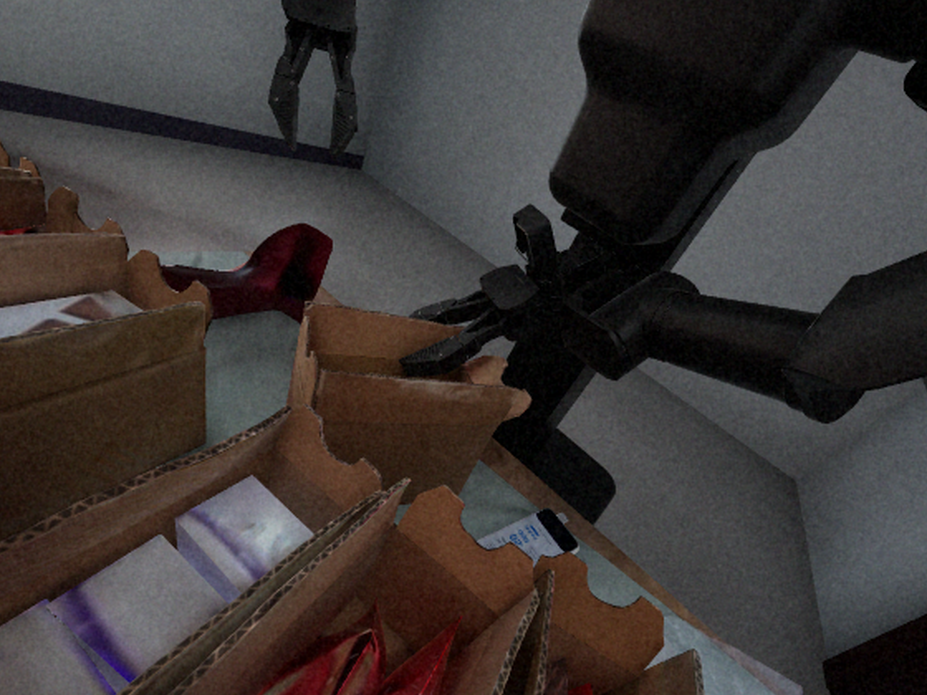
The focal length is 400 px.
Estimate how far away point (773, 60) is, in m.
0.37
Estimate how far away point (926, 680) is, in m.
1.04
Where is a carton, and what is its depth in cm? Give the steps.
Pixel: (0, 207)
Endpoints: (32, 177), (32, 226)
Size in the image = 226 - 177 = 49 px
Actual size ≈ 4.9 cm
Depth = focal length · actual size / size in the image = 400 · 4.9 / 49 = 40.0 cm
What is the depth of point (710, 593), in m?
1.37
